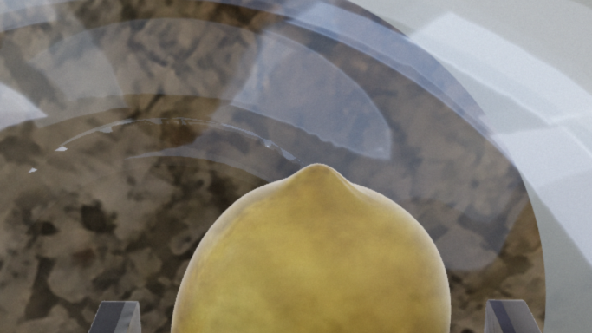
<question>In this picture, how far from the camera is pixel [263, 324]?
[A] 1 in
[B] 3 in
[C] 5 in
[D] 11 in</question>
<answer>C</answer>
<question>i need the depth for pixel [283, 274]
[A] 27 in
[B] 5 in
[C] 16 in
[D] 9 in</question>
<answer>B</answer>
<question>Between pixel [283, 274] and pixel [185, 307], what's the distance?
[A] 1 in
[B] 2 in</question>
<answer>A</answer>
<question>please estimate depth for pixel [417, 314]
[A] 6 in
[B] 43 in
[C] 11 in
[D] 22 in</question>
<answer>A</answer>
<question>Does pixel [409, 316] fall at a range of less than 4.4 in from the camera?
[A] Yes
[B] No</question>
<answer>B</answer>
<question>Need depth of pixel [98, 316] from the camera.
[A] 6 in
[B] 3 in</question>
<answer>A</answer>
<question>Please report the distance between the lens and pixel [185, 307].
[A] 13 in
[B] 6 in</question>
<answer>B</answer>
